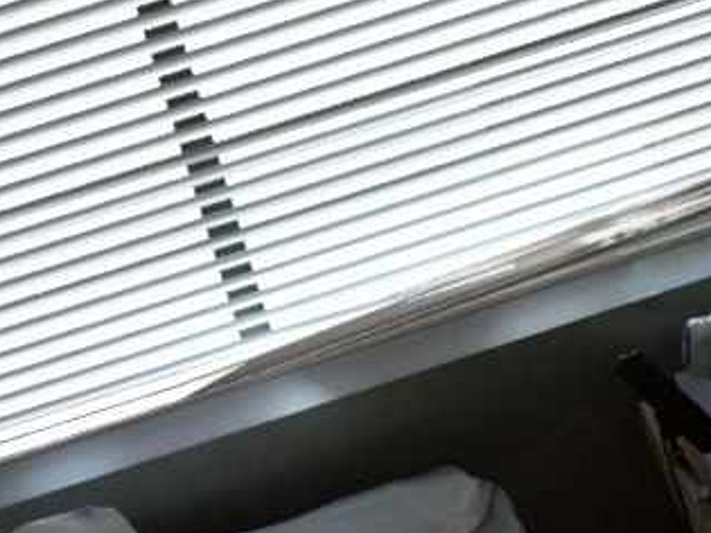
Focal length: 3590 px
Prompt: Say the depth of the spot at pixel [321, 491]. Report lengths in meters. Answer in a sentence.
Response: The camera sees the spot at pixel [321, 491] at a depth of 5.15 m.

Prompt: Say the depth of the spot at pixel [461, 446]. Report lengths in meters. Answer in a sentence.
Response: From where the picture was taken, the spot at pixel [461, 446] is about 5.16 m away.

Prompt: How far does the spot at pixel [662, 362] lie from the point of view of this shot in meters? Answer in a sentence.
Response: In this image, the depth of the spot at pixel [662, 362] is roughly 5.14 m.

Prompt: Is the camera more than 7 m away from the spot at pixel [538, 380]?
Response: no

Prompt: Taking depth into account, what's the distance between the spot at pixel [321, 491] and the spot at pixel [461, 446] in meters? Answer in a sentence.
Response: The spot at pixel [461, 446] lies at a distance from the spot at pixel [321, 491] of about 0.21 m.

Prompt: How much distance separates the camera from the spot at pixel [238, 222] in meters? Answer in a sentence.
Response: From the lens, the spot at pixel [238, 222] is about 4.81 m away.

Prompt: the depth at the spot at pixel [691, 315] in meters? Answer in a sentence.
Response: Seen from the camera, the spot at pixel [691, 315] lies at a depth of 5.08 m.

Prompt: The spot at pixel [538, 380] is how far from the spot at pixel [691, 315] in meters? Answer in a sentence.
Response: The spot at pixel [691, 315] and the spot at pixel [538, 380] are 0.24 m apart.

